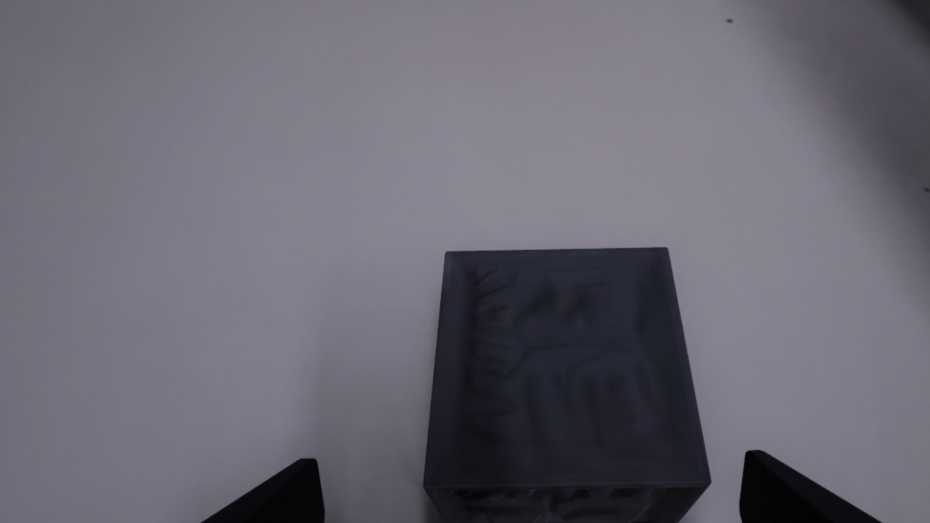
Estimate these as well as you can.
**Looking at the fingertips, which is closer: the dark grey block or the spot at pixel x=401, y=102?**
The dark grey block

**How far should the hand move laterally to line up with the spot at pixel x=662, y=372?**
Right: 27 millimeters

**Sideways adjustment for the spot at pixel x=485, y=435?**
Left: 9 millimeters

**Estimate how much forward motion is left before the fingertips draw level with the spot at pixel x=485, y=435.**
9 millimeters

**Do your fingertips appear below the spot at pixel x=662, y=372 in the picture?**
Yes

